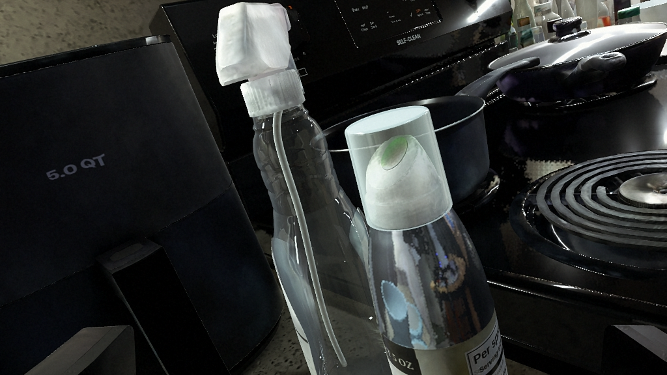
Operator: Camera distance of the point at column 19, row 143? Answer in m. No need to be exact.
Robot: 0.26 m
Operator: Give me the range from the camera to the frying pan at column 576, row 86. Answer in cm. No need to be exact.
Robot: 60 cm
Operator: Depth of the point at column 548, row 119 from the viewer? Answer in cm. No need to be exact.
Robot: 64 cm
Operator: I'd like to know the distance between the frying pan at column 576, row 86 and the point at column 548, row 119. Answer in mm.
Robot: 59 mm
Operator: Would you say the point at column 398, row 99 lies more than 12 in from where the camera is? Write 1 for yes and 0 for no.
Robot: 1
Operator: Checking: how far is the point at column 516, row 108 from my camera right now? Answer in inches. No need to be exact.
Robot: 29 in
